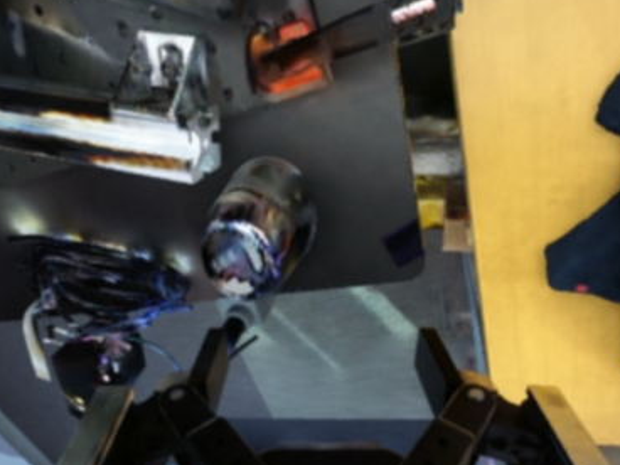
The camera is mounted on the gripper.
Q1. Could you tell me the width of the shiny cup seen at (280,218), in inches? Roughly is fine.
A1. about 3 inches

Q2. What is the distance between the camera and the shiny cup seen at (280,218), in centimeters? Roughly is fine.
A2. about 23 centimeters

